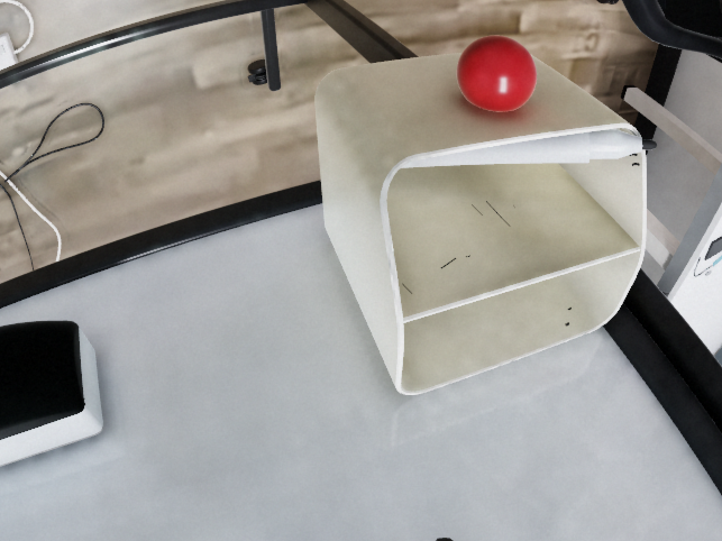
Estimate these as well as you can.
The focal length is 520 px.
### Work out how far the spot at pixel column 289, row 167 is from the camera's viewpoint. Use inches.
51.2

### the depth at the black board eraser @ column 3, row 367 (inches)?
7.0

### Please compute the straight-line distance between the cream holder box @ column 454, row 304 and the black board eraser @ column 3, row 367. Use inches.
7.3

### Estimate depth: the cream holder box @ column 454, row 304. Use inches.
7.3

